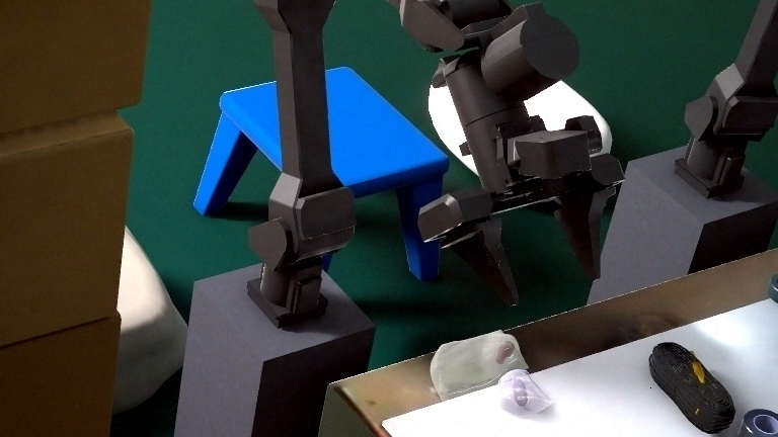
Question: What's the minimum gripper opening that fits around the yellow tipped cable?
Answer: 0.05 meters

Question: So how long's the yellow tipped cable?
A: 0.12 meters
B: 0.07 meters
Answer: A

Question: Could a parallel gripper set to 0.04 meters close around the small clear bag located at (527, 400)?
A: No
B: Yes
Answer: A

